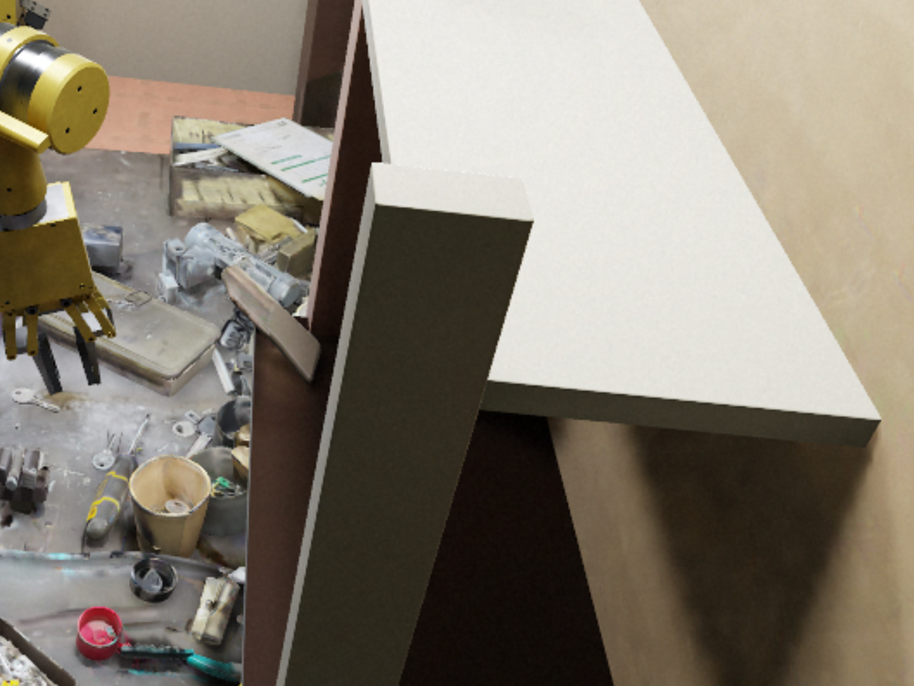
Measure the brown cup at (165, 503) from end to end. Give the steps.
Actual size ≈ 8.5 cm
Edges: (153, 547), (179, 456)
Apparent size = √((179 - 153)² + (547 - 456)²) = 95 px
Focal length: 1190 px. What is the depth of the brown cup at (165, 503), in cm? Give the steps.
Distance from the camera = focal length × actual size / apparent size = 1190 × 8.5 / 95 = 106.5 cm
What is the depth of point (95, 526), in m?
1.069
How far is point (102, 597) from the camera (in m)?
1.035
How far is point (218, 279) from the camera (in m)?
1.428
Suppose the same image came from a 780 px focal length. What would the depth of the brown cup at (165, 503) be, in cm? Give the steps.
Distance from the camera = focal length × actual size / apparent size = 780 × 8.5 / 95 = 69.8 cm
